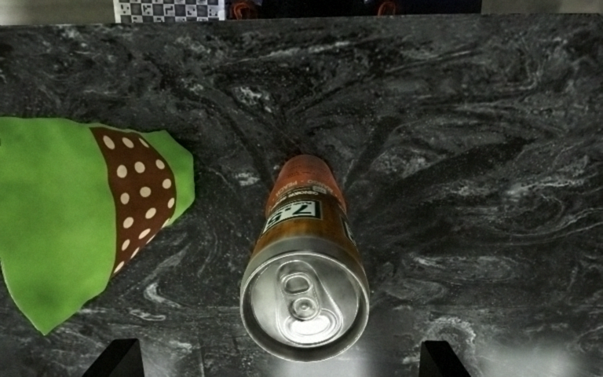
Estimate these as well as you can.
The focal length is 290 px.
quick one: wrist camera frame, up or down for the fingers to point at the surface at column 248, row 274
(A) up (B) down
A

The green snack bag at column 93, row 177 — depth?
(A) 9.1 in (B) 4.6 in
A

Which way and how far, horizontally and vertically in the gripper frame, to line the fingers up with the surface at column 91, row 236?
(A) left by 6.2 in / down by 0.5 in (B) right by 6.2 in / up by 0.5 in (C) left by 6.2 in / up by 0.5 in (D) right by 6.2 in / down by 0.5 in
A

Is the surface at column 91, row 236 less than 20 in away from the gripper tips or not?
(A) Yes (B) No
A

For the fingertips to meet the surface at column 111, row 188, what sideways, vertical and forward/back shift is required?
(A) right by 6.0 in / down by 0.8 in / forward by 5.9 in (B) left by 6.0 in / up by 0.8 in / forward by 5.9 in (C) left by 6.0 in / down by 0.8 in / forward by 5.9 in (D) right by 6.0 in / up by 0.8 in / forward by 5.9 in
B

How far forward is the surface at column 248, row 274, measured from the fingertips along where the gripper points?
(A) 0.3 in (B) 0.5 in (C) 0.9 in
C

